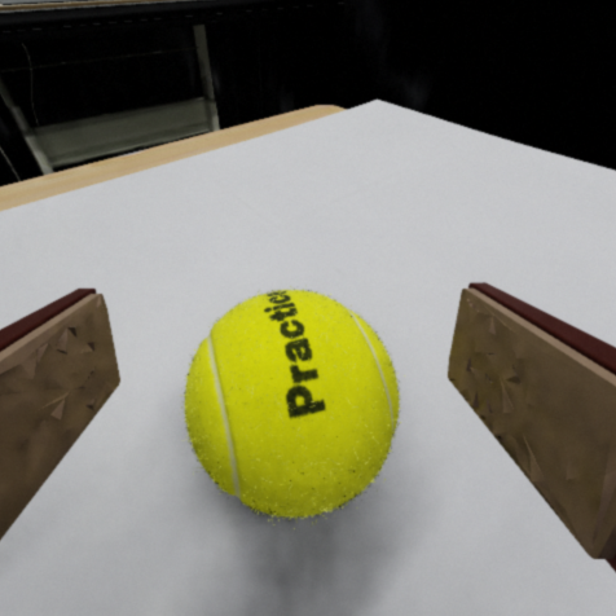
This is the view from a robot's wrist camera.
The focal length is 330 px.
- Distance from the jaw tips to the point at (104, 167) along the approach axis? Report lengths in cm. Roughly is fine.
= 31
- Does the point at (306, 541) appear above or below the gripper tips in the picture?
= Below.
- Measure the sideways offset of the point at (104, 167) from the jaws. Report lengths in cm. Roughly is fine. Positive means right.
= -19
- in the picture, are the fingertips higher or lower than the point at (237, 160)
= Lower.
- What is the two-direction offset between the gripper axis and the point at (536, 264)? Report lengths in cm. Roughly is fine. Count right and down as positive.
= 16, 2
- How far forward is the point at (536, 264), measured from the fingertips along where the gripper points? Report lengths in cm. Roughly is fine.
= 13
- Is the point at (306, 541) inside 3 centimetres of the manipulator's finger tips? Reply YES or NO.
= NO.
